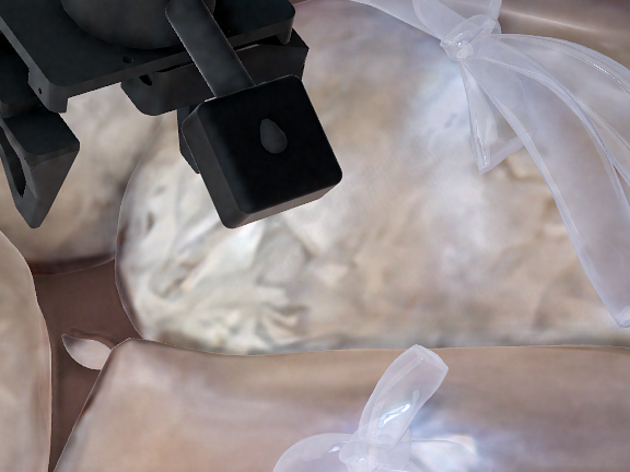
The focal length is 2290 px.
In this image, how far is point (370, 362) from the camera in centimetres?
89.5

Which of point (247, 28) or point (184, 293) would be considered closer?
point (247, 28)

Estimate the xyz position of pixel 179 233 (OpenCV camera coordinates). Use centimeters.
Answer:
(-5.7, -0.1, 97.0)

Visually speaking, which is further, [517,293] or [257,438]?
[517,293]

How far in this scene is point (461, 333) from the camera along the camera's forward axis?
92.5 centimetres

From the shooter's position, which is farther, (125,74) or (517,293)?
(517,293)

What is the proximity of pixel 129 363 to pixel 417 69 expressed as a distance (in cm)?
17.6

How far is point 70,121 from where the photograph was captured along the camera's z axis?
1.005 m

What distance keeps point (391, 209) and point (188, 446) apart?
0.144 meters

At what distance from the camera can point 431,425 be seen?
2.702ft

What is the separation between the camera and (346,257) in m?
0.950

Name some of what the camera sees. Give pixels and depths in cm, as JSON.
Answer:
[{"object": "garlic clove", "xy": [88, 356], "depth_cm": 96.8}]

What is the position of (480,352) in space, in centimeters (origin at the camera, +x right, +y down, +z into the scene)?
(6.5, 4.5, 89.6)

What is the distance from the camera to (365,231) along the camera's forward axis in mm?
954

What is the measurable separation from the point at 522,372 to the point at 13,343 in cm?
19.6

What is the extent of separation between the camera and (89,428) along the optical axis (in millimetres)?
911

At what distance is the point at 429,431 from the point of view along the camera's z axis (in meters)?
0.822

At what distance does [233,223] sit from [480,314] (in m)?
0.177
